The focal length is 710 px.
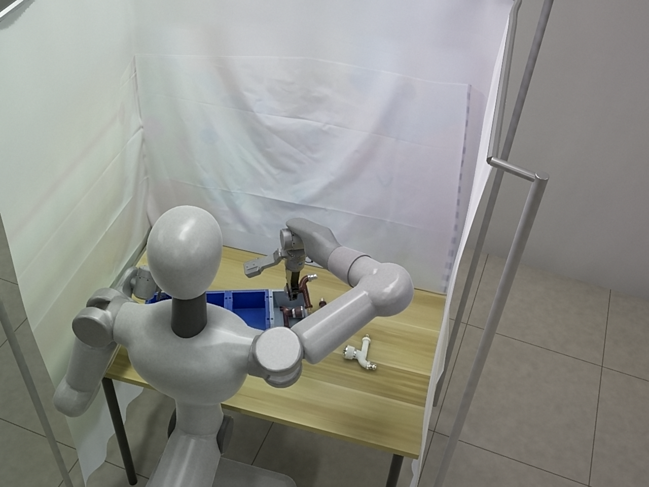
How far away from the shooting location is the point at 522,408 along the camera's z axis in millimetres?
2891

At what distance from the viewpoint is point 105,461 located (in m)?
2.616

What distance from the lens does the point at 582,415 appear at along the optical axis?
9.449ft

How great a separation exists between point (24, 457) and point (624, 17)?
2745 mm

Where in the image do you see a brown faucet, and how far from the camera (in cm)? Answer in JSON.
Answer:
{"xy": [302, 290], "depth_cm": 208.9}

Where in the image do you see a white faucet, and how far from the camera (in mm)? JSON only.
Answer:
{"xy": [357, 354], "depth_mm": 2081}

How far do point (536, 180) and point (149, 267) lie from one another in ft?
2.579

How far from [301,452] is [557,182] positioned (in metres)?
1.614

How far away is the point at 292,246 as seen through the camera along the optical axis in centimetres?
186.4

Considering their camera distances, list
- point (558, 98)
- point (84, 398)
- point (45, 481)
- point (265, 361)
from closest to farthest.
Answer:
point (265, 361)
point (84, 398)
point (45, 481)
point (558, 98)

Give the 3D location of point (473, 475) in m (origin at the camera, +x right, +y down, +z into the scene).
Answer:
(0.562, 0.872, 2.659)

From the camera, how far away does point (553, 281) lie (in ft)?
11.258

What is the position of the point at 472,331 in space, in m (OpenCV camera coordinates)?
(0.663, 0.395, 3.173)

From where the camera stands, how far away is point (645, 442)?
2806 mm

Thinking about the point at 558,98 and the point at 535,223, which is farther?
the point at 535,223

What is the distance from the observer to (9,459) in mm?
2601

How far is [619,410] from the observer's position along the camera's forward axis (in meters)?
2.910

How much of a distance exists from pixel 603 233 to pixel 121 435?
2244 millimetres

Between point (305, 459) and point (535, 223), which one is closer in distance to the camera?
point (305, 459)
